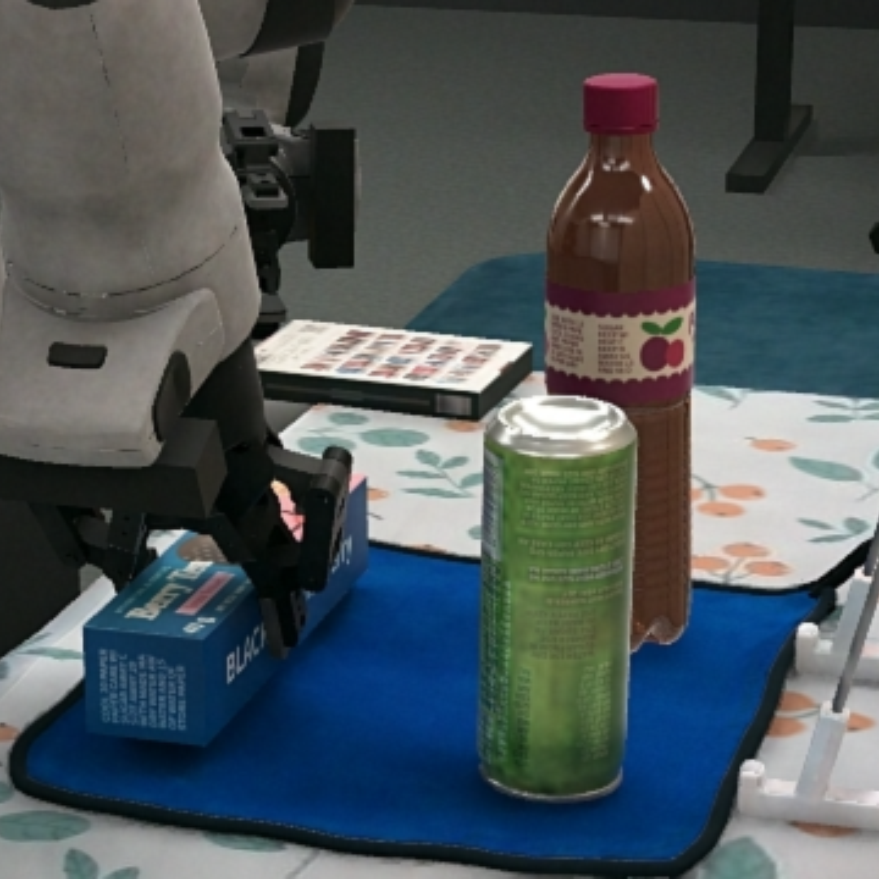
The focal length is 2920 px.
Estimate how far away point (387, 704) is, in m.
1.188
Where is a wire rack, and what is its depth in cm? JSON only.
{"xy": [755, 797], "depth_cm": 109.5}
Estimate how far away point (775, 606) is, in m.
1.296
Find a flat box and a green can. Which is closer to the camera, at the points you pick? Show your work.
Flat box: at (435, 382), depth ≈ 157.1 cm
Green can: at (577, 726), depth ≈ 108.5 cm
Depths: 108.5 < 157.1
Closer to the camera: green can
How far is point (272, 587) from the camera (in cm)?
115.3
